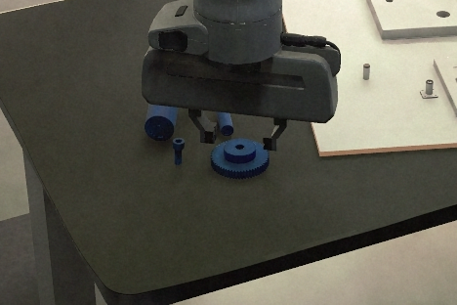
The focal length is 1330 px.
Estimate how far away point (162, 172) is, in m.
1.395
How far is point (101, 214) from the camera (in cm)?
133.4
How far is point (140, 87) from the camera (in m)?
1.544
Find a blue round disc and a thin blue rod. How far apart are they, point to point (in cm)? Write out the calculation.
Blue round disc: at (242, 159), depth ≈ 138.5 cm
Thin blue rod: at (227, 118), depth ≈ 145.4 cm
Gap in the image plane ≈ 4.3 cm
Depth gap = 145.4 − 138.5 = 6.9 cm
Distance = √(gap in the image plane² + depth gap²) = √(4.3² + 6.9²) = 8.1 cm
